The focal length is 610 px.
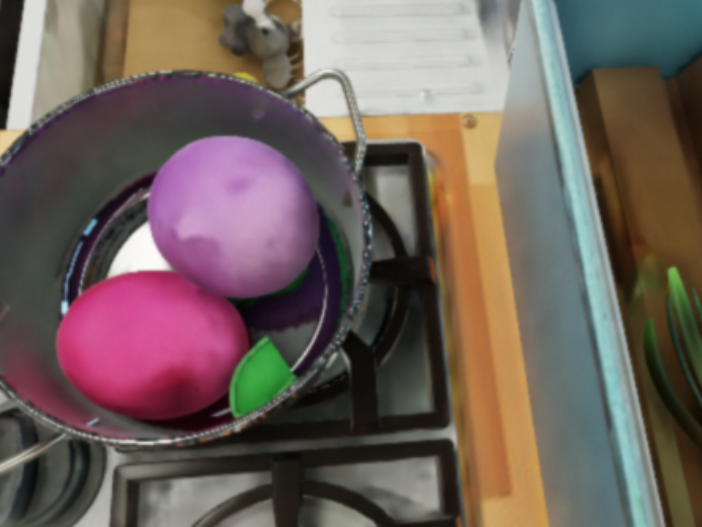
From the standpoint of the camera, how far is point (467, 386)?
11.14 inches

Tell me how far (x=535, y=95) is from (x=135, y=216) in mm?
178

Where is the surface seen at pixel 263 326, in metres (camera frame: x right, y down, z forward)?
(-0.036, 0.026, 0.254)

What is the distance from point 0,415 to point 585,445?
0.227 metres

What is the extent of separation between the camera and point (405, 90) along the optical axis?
0.340 metres

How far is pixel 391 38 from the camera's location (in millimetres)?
352

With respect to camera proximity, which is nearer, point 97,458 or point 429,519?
point 429,519

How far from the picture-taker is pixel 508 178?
0.232 m

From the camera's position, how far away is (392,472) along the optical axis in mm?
257

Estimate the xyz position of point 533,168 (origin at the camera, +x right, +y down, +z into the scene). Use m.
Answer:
(0.057, -0.030, 0.186)

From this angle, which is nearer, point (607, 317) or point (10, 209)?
point (607, 317)

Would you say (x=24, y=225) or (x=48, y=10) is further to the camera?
(x=48, y=10)

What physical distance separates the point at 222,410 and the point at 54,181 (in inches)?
4.18

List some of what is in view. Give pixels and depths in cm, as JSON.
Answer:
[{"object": "purple rounded toy", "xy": [233, 211], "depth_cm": 20.7}, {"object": "pink toy", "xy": [149, 315], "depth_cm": 21.7}, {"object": "grey plush toy", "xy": [271, 37], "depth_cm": 42.3}]

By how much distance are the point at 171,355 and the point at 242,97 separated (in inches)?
3.80

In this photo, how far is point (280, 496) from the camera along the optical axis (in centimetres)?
23.6

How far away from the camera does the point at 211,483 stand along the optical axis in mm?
257

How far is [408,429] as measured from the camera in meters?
0.253
